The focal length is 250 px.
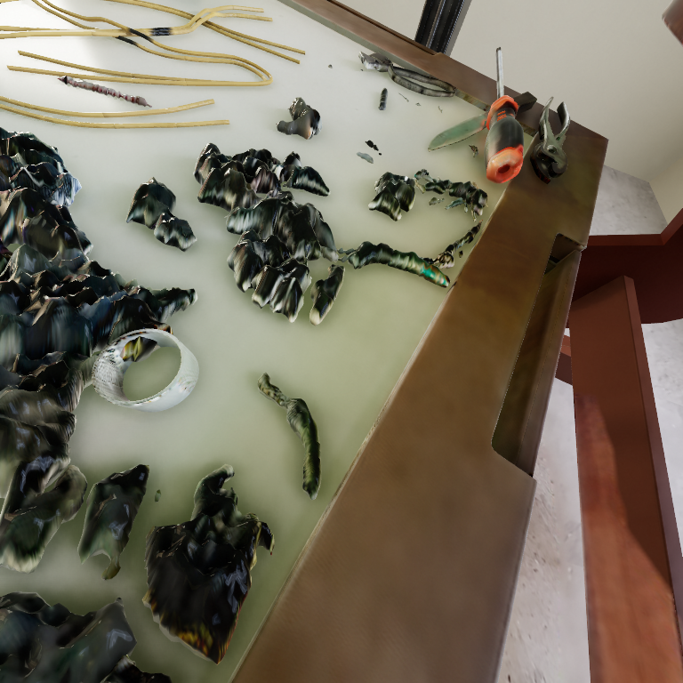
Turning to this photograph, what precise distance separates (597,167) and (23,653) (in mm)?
567

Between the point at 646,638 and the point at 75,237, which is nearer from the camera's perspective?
the point at 75,237

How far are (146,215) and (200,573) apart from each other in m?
0.189

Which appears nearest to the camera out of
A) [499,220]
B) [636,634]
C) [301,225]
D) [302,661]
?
[302,661]

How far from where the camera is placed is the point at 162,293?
5.47 inches

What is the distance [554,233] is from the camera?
232 millimetres

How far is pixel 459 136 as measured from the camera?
27.9 centimetres

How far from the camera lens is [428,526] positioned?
4.55 inches

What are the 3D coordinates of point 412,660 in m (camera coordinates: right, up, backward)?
(0.027, -0.124, -0.096)

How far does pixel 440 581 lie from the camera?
0.108m

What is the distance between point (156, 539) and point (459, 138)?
407mm

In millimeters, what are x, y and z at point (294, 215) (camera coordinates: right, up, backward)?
(-32, 85, -168)

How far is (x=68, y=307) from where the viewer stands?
112 mm

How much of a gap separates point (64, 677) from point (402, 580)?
0.114 metres

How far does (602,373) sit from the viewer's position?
1.917 ft

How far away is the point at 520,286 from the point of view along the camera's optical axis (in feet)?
0.635

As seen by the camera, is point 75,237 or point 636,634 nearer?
point 75,237
